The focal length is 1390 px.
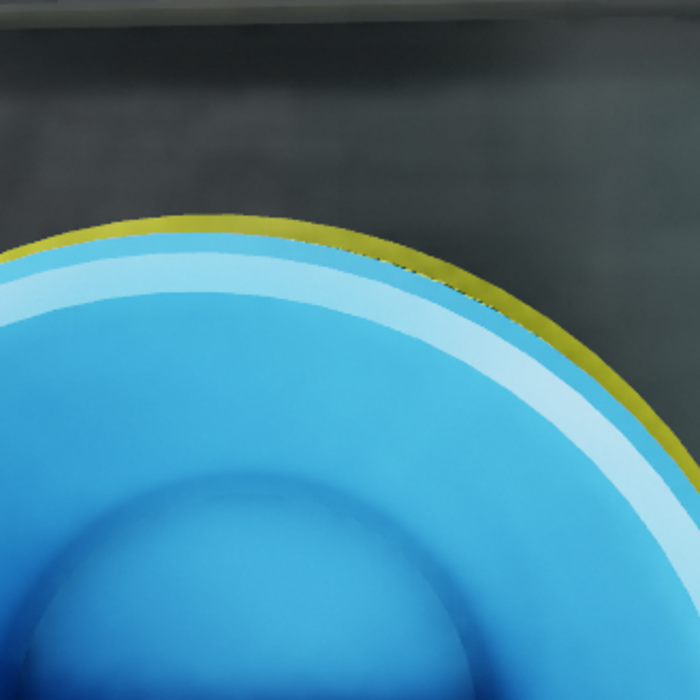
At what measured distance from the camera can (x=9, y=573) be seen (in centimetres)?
13.9

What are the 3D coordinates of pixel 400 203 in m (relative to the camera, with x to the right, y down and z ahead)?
(0.006, -0.018, 0.174)

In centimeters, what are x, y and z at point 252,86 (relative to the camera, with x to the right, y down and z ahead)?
(-1.2, -3.3, 17.6)

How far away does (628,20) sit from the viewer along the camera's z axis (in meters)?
0.18

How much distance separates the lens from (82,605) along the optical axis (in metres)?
0.15

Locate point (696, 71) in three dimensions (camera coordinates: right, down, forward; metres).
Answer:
(0.044, -0.036, 0.178)

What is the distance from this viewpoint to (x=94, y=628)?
15.3cm

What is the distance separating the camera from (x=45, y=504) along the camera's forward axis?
0.430 feet

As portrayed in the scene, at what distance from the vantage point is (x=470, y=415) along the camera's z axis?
0.09 m

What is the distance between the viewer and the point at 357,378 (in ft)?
0.32

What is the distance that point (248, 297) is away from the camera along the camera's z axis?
0.09 meters

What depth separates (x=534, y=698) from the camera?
0.435ft
